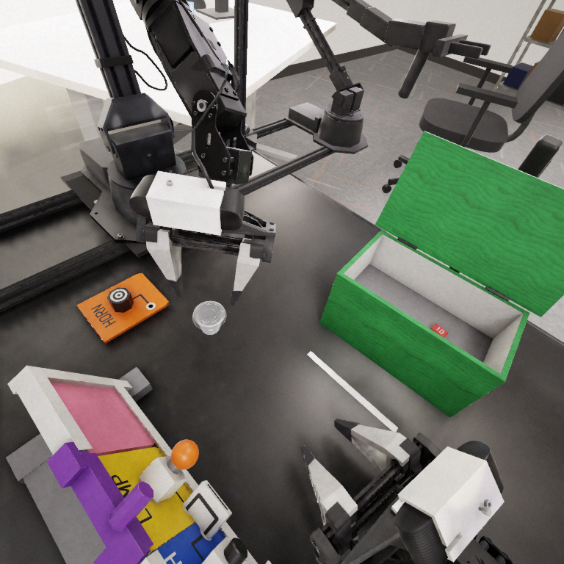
(1) Range to the box at (x=465, y=195)? A rough figure will do. Tell me briefly.
Solution: Around 16 inches.
(2) I'm wondering how far the spot at (x=306, y=435) is from the spot at (x=225, y=333). A rough figure will do. Tell me briefly.
Solution: Around 7 inches.
(3) Quick one: depth of the horn panel at (x=109, y=311)? A rough figure will do. Tell me briefly.
Solution: 18 inches.
(4) i need the depth for the spot at (x=306, y=435)
A rough figure will do. Tell me briefly.
Solution: About 16 inches from the camera.
(5) I want to know how far the spot at (x=386, y=311) is from the camera. A rough figure will do. Answer in a sentence.
Solution: The depth is 16 inches.
(6) If I'm looking through this camera, how far away is the spot at (x=13, y=214)? A rough figure will do. Tell me briefly.
Solution: Roughly 22 inches.
